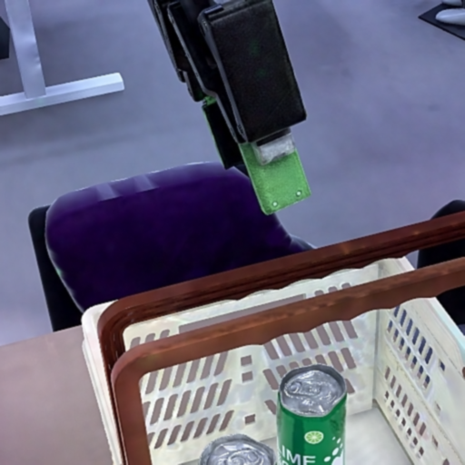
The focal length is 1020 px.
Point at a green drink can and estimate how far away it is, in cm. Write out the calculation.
Position in the image: (313, 440)
Endpoints: (276, 414), (346, 414)
Apparent size = 346 − 276 = 70 px
True size ≈ 5.2 cm
Depth = focal length × true size / apparent size = 1020 × 5.2 / 70 = 75.8 cm
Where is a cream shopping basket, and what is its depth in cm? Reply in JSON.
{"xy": [163, 309], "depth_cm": 54.7}
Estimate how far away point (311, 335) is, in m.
1.002
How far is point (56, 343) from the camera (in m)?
1.014
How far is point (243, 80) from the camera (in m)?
0.408
